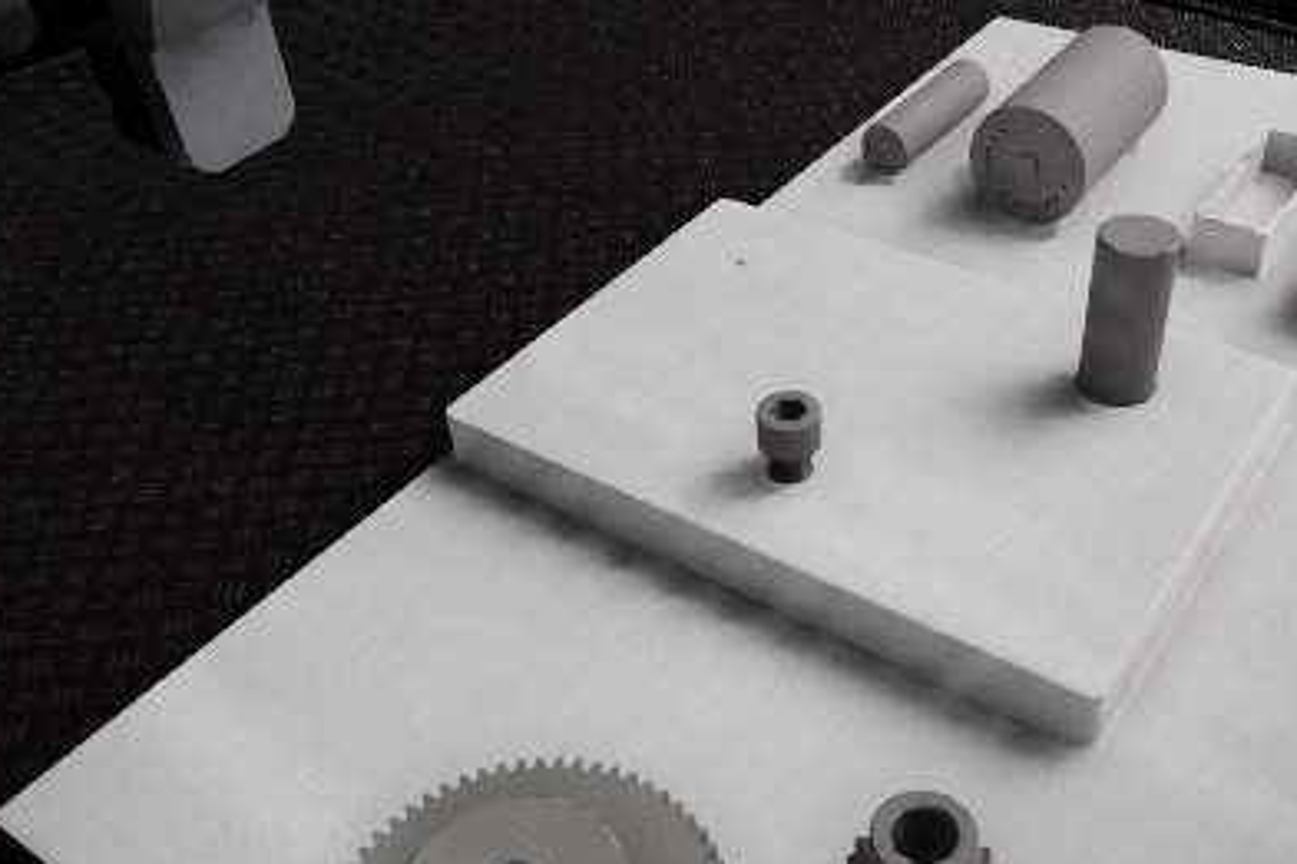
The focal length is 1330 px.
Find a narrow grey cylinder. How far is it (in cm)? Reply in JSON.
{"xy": [947, 100], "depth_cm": 38.4}
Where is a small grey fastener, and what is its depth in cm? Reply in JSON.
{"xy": [792, 412], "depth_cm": 26.0}
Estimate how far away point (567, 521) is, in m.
0.277
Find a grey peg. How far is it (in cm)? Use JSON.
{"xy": [1143, 249], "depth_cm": 25.2}
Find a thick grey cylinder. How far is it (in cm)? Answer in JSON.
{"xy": [1086, 97], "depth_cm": 34.3}
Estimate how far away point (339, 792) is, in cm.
22.9
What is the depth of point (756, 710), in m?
0.237
